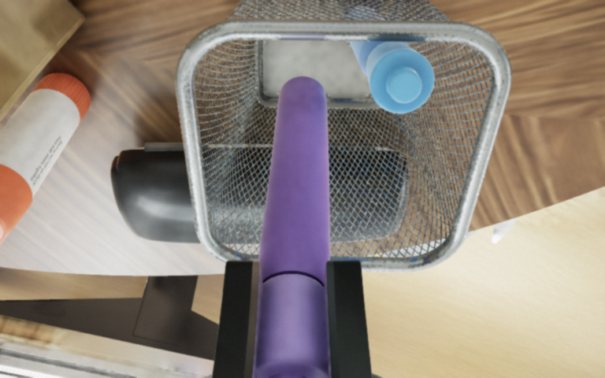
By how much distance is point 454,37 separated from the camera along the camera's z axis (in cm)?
15.1

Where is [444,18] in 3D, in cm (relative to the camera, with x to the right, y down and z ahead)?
(4.6, -5.5, 17.5)

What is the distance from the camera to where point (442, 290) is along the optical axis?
1822 millimetres

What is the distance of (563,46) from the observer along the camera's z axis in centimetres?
26.7

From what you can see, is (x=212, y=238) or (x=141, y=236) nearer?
(x=212, y=238)

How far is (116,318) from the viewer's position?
82.9 centimetres

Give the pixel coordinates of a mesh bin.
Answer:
(311,35)

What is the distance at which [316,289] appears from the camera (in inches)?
4.40

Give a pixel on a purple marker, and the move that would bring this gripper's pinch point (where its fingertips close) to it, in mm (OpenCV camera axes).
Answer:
(292, 248), offset (0, -8, 3)

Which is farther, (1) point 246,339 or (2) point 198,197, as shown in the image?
(2) point 198,197

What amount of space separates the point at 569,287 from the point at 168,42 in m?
1.851

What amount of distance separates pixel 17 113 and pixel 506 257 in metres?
1.676

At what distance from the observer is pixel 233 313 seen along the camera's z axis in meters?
0.098

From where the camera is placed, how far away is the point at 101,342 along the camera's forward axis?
766 millimetres

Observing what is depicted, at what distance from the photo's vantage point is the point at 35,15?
0.228 m

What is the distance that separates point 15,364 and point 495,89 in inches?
29.48

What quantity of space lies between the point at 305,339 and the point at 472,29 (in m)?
0.100

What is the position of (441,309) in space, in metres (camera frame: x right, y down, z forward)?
(0.487, 0.421, 1.891)

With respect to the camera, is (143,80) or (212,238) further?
(143,80)
